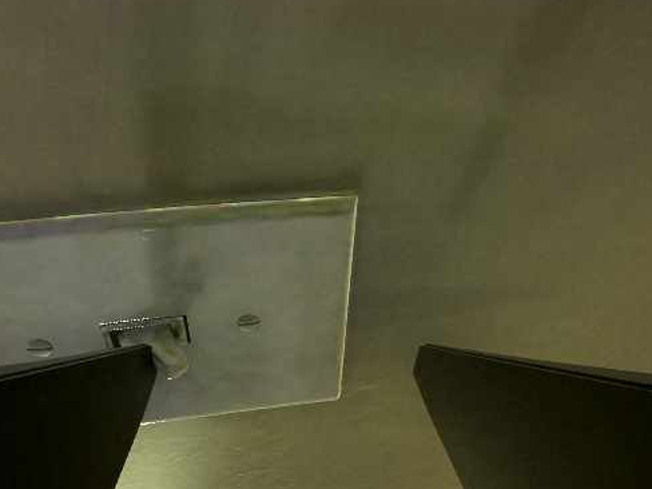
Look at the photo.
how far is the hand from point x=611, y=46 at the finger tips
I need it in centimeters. 11.3 cm.
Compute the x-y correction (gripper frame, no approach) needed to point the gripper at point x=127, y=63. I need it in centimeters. 3.4 cm left, then 7.6 cm up.
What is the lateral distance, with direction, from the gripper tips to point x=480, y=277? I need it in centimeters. 6.3 cm right.
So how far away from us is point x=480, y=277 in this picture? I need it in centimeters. 11.8 cm.
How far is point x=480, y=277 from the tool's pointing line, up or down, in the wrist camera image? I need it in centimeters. 1.2 cm up.
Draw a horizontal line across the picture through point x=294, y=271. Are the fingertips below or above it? Below.
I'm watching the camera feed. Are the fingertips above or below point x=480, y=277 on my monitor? Below.
